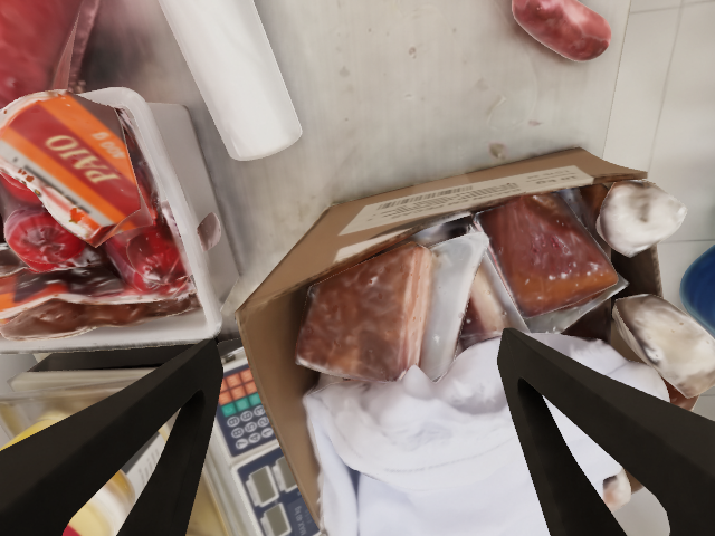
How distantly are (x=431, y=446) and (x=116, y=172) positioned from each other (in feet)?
0.795

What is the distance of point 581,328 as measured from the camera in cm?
29.3

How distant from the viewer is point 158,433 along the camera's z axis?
1.330 feet

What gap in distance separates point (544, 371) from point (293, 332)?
0.191 meters

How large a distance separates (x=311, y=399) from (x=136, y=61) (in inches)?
13.31

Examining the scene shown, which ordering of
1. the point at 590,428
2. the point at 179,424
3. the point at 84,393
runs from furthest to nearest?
the point at 84,393 → the point at 179,424 → the point at 590,428

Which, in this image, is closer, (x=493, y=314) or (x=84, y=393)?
(x=493, y=314)

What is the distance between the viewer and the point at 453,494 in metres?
0.260

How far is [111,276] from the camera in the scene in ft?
1.086

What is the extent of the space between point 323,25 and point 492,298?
0.847 feet

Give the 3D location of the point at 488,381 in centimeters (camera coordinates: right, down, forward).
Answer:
(7.0, 6.1, 20.4)

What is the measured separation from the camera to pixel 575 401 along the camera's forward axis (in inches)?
3.04

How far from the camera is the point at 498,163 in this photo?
344mm

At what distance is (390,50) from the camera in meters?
0.317

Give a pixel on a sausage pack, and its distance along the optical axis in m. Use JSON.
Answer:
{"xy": [85, 149], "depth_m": 0.227}

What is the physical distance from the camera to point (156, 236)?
30.8cm

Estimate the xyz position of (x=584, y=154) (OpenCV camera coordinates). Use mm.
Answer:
(180, -90, 301)

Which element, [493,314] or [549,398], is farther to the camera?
[493,314]
